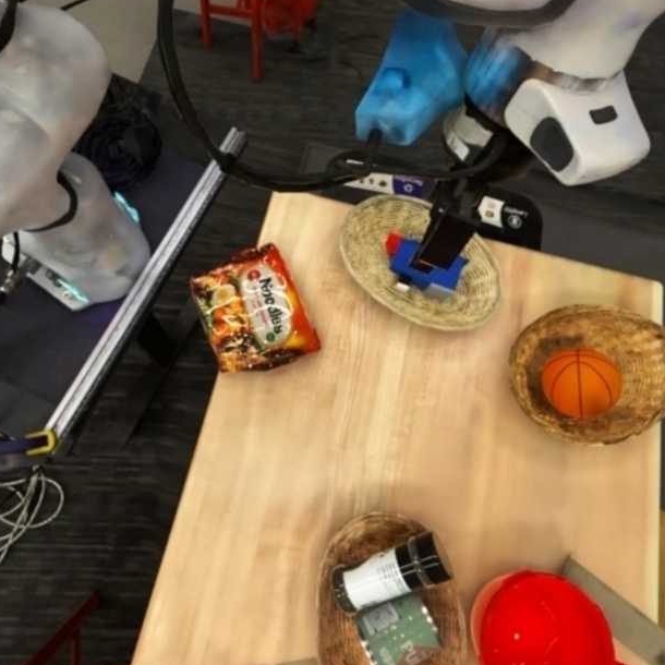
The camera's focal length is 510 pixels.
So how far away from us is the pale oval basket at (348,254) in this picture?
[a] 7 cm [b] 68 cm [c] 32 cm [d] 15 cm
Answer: [b]
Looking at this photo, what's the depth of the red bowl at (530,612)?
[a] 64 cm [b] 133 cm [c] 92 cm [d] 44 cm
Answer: [a]
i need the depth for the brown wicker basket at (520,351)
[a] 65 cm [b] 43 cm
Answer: [a]
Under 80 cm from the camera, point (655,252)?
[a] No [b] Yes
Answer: [a]
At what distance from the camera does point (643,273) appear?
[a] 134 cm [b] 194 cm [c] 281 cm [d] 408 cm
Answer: [b]
